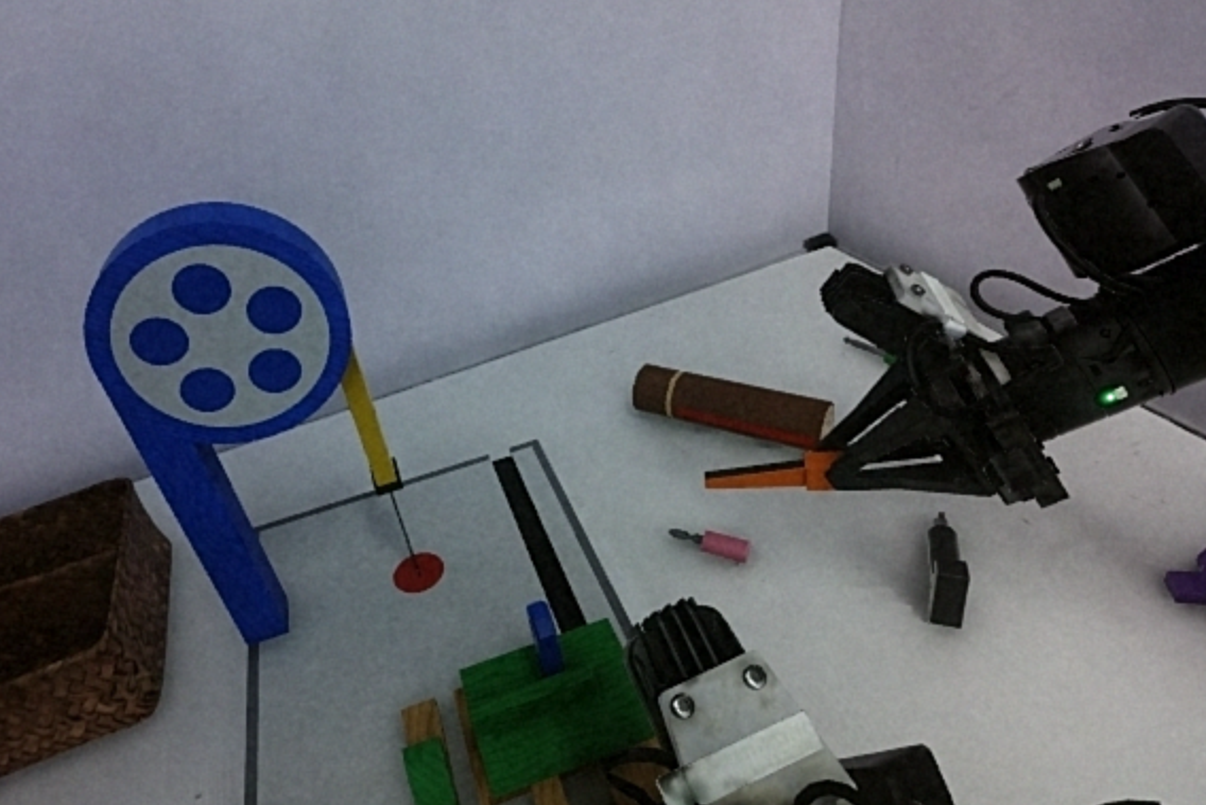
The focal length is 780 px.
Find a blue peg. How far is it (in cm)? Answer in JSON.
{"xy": [546, 627], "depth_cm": 36.9}
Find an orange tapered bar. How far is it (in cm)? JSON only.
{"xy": [799, 470], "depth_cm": 45.2}
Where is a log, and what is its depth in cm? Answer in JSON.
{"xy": [773, 413], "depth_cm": 64.3}
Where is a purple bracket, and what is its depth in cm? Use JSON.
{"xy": [1198, 591], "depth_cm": 48.0}
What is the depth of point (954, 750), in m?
0.436
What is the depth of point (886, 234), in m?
0.896
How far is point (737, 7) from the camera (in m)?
0.800
